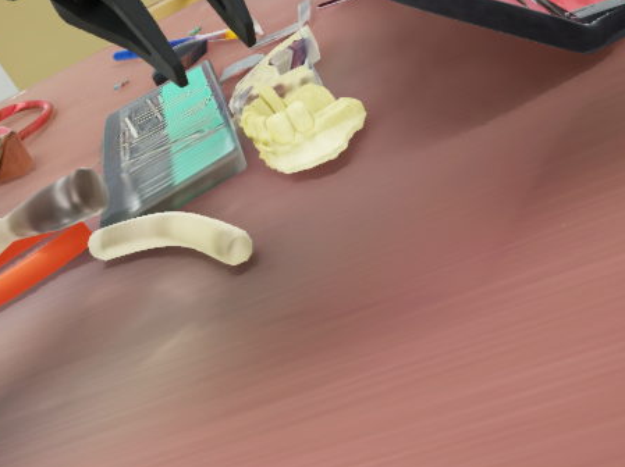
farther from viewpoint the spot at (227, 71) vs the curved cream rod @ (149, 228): The spot at (227, 71)
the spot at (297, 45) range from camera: 404 mm
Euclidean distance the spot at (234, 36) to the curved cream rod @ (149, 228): 214 mm
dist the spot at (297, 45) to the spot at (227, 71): 64 mm
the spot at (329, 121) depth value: 318 mm
